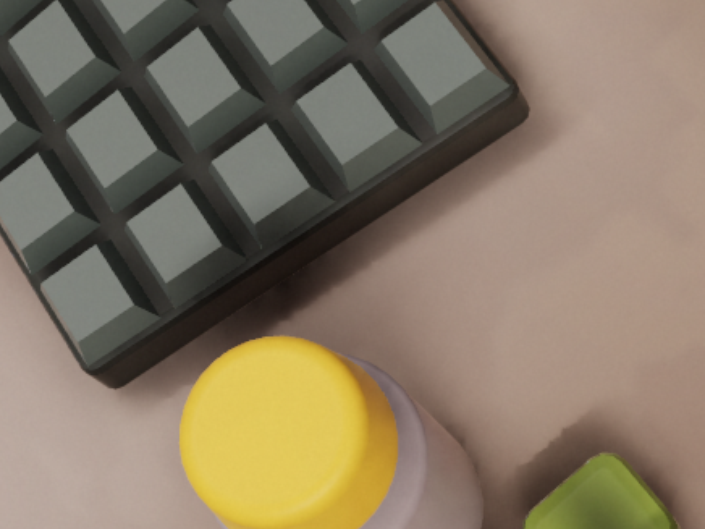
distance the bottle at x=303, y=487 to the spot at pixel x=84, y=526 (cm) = 10.2
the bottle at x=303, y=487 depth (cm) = 38.4
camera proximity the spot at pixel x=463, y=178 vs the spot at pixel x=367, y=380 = spot at pixel x=367, y=380
